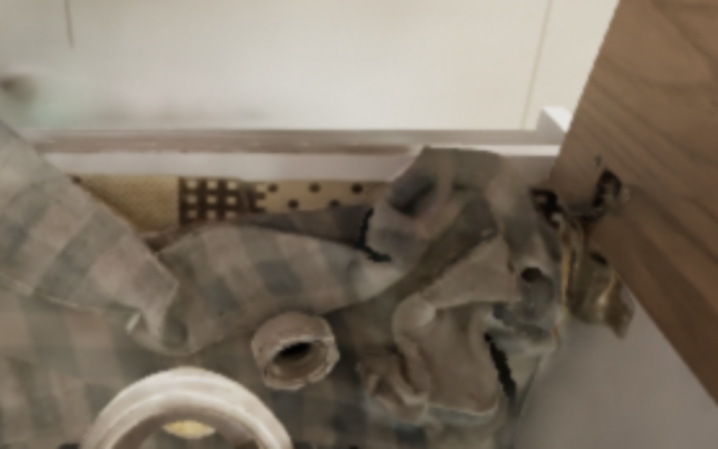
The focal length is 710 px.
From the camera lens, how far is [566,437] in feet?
1.365

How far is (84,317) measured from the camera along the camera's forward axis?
0.413 meters

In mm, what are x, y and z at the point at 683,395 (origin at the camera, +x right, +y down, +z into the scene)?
(127, 70, 322)

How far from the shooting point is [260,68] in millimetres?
671

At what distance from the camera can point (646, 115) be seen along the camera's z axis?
332 millimetres

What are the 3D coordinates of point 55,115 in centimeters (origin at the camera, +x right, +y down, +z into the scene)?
(-29.9, -10.8, 66.2)

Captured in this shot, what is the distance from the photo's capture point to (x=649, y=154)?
32.6 centimetres

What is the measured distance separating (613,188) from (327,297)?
15.3 cm

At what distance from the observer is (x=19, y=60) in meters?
0.631

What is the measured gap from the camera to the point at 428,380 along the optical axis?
457 millimetres

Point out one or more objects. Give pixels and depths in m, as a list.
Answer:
- patterned mat [141, 198]: 0.392 m
- crumpled rag [423, 372]: 0.455 m
- coupling nut [301, 330]: 0.403 m

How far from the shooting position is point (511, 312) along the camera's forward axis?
1.415 feet

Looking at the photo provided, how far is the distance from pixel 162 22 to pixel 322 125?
182 mm

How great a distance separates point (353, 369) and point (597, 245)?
6.84 inches

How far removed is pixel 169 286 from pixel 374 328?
129 millimetres
